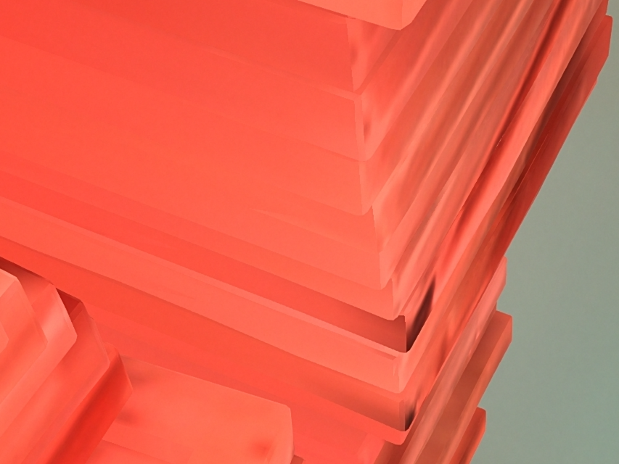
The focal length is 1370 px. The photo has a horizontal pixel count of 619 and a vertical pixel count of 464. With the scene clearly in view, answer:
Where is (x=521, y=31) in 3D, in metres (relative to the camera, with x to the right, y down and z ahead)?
(0.066, -0.062, 0.425)

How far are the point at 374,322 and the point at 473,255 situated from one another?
0.09 m

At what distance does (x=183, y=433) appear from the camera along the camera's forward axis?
369 mm

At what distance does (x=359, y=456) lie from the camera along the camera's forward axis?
0.51m

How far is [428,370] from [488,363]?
0.781ft

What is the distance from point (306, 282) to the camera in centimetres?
41.5

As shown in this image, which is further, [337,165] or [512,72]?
[512,72]

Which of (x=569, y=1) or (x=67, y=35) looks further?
(x=569, y=1)

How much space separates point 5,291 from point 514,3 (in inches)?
7.76

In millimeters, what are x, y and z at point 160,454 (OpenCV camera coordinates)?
(-41, 61, 375)

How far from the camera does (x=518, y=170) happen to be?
518 millimetres

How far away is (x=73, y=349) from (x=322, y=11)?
98mm

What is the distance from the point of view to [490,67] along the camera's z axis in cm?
40.0

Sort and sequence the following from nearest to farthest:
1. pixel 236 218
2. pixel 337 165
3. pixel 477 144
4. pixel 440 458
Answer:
pixel 337 165 → pixel 236 218 → pixel 477 144 → pixel 440 458

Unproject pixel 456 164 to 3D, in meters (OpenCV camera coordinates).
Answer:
(0.044, -0.020, 0.409)

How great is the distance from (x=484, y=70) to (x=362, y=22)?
10.8 cm

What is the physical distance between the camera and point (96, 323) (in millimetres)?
557

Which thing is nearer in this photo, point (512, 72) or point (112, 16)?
point (112, 16)

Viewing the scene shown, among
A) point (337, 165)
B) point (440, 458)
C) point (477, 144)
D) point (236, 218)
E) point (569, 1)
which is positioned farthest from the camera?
point (440, 458)

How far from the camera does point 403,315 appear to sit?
16.14 inches

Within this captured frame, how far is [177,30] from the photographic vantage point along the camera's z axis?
32.1cm

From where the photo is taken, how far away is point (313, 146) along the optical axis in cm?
33.0

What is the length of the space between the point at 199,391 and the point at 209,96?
0.09 metres
